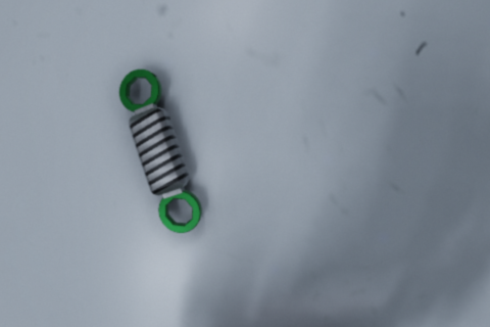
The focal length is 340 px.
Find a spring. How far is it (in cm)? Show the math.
Pixel: (158, 170)
Edge pixels: (138, 158), (178, 145)
Apparent size = √((178 - 138)² + (158 - 145)²) = 42 px
True size ≈ 1.7 cm
Depth = focal length × true size / apparent size = 340 × 1.7 / 42 = 13.8 cm
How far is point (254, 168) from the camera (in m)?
0.141
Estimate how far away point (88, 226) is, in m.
0.144
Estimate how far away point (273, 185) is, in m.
0.142
